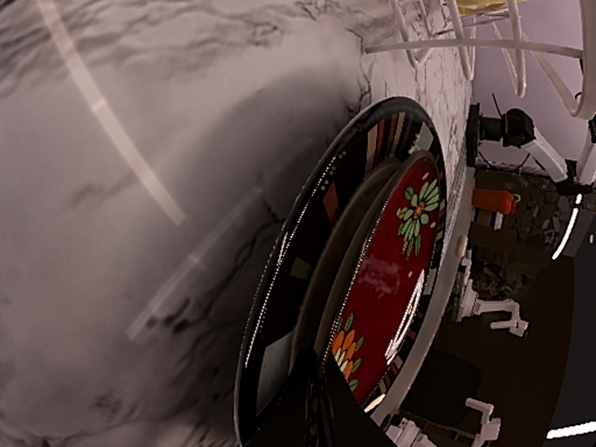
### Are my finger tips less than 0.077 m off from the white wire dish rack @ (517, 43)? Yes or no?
no

